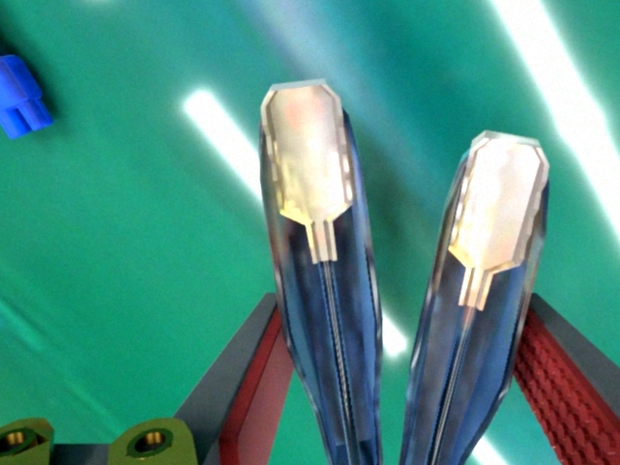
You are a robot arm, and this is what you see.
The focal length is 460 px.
In terms of distance from the camera, does pixel 280,153 exceed pixel 341,363?
No
Estimate how far from the lens pixel 530,347 is. Give it in inches.
4.3 in
Which is nearer in depth, pixel 525,280 or pixel 325,385?
Pixel 525,280
Where along the depth axis is pixel 464,247, counting from the camera? Give it in inches.
4.3 in
From where this photo was taken, how far away is pixel 570,459? Give it in inches.
3.4 in
What is the direct line distance between pixel 341,363 and pixel 525,280? Give it in inches.
2.3 in
